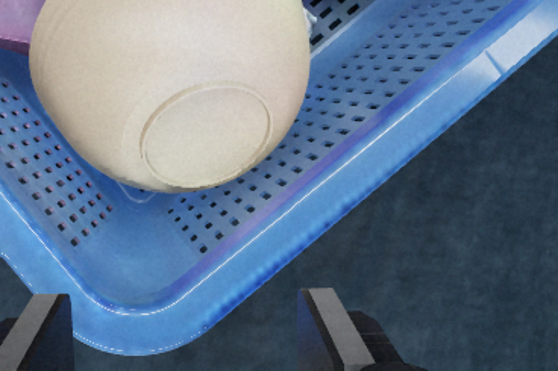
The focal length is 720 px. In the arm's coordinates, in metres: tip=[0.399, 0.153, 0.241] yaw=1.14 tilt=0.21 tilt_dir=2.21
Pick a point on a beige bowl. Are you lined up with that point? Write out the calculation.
Beige bowl: at (217, 50)
Going straight down, the gripper lands at: (154, 251)
Offset right in the picture ≈ 0.019 m
Offset up in the picture ≈ 0.075 m
Picture right, in the arm's axes = (cos(yaw), sin(yaw)) = (cos(1.14), sin(1.14)) = (0.418, 0.909)
Picture up, in the arm's axes = (-sin(yaw), cos(yaw)) = (-0.909, 0.418)
Move = offset right × picture right + offset up × picture up = 0.019 × (0.418, 0.909) + 0.075 × (-0.909, 0.418) = (-0.060, 0.049) m
New position = tip + move = (0.399, 0.153) + (-0.060, 0.049) = (0.339, 0.202) m
Distance to move = √((-0.060)² + 0.049²) = 0.077 m
Lined up (within 0.02 m)? 0.077 ≥ 0.02, so no
